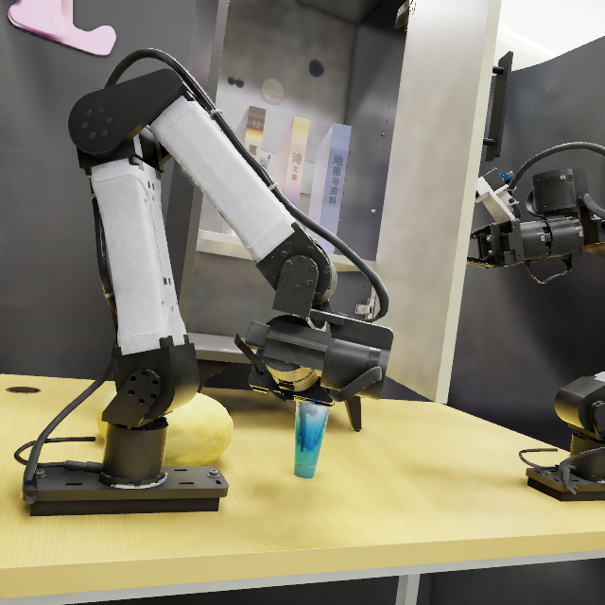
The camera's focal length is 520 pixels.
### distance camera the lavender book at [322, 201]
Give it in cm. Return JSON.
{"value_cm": 98.2}

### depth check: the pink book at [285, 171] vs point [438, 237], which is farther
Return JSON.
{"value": "pink book at [285, 171]"}

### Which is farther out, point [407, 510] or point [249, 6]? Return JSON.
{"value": "point [249, 6]"}

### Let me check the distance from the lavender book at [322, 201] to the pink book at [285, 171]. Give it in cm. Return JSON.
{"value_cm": 9.0}

